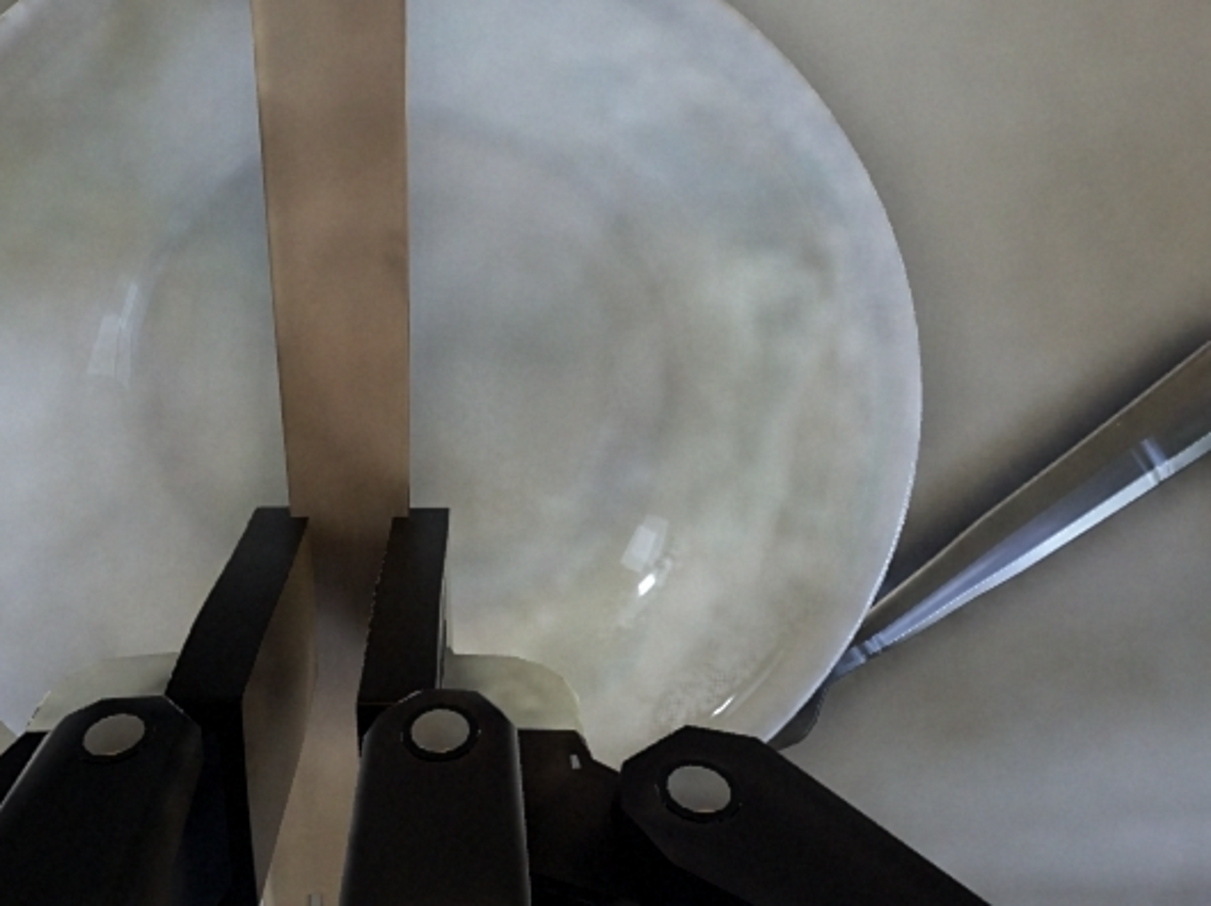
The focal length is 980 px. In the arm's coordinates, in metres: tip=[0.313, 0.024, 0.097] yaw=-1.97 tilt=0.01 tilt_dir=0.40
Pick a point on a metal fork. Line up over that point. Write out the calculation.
Metal fork: at (1072, 499)
Where the gripper would land: (386, 450)
Error right in the picture ~ 0.108 m
Error up in the picture ~ -0.007 m
Picture right, in the arm's axes = (cos(yaw), sin(yaw)) = (cos(-1.97), sin(-1.97)) = (-0.389, -0.921)
Picture up, in the arm's axes = (-sin(yaw), cos(yaw)) = (0.921, -0.389)
Move = error right * picture right + error up * picture up = 0.108 * (-0.389, -0.921) + (-0.007) * (0.921, -0.389) = (-0.048, -0.097) m
Goal = tip + move = (0.313, 0.024) + (-0.048, -0.097) = (0.265, -0.073) m
Distance to move = sqrt((-0.048)**2 + (-0.097)**2) = 0.108 m
Lined up before the move (within 0.02 m)? 0.108 >= 0.02, so no
